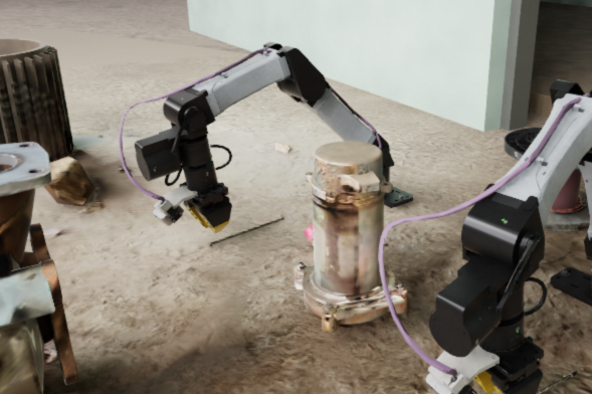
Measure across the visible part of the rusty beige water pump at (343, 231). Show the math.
True size ≈ 28.1 cm
Edges: (341, 326), (345, 140)
Apparent size = sqrt((345 - 341)^2 + (326 - 140)^2) = 186 px
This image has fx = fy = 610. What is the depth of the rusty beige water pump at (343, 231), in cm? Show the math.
Distance from the camera = focal length * true size / apparent size = 610 * 28.1 / 186 = 92.2 cm
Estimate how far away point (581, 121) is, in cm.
73.0
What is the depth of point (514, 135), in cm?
141.1
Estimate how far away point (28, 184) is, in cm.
66.6
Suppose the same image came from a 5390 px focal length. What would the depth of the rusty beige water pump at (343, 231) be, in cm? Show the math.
Distance from the camera = focal length * true size / apparent size = 5390 * 28.1 / 186 = 814.3 cm
